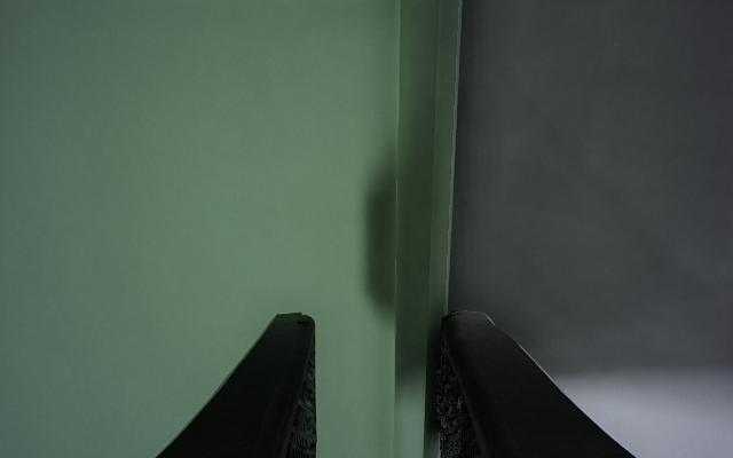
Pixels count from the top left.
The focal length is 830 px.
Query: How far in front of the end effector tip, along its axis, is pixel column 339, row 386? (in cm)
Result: ~1.8 cm
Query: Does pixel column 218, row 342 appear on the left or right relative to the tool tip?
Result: left
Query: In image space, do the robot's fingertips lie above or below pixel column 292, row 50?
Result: below
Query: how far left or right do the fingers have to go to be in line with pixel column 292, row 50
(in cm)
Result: left: 1.3 cm
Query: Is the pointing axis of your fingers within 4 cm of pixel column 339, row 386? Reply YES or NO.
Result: YES
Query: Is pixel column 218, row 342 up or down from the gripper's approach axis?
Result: down
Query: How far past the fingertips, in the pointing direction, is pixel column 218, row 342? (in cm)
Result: ~3.2 cm
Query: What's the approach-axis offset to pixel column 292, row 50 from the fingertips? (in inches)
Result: ~0.9 in
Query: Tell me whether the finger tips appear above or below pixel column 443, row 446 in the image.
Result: above
